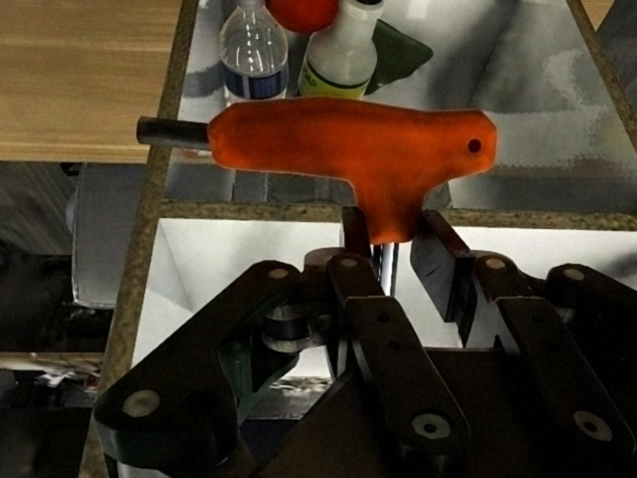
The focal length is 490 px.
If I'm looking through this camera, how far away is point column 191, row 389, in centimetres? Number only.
8.4
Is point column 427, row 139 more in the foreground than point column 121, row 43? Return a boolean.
true
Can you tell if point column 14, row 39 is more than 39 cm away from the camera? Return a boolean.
true
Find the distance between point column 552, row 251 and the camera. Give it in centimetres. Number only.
29.5
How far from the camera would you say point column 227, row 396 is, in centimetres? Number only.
8.3
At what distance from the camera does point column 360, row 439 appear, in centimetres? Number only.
7.9
